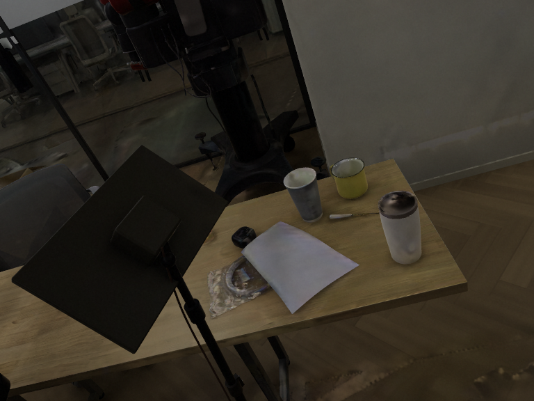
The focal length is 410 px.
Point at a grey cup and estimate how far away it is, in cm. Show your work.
Location: (307, 205)
Edge pixels: (298, 168), (307, 222)
Size in the image = √((307 - 298)² + (222 - 168)²) = 55 px
True size ≈ 15.5 cm
Depth = focal length × true size / size in the image = 410 × 15.5 / 55 = 115.5 cm
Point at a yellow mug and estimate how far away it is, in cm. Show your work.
Location: (352, 170)
Edge pixels: (345, 158), (352, 198)
Size in the image = √((352 - 345)² + (198 - 158)²) = 41 px
True size ≈ 11.9 cm
Depth = focal length × true size / size in the image = 410 × 11.9 / 41 = 119.0 cm
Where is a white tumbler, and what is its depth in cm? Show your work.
Location: (404, 235)
Edge pixels: (385, 238), (420, 232)
Size in the image = √((420 - 385)² + (238 - 232)²) = 36 px
True size ≈ 7.4 cm
Depth = focal length × true size / size in the image = 410 × 7.4 / 36 = 84.3 cm
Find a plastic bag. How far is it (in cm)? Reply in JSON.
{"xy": [225, 284], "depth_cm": 106.3}
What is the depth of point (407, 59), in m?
1.762
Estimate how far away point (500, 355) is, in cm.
138.4
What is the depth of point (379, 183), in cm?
120.1
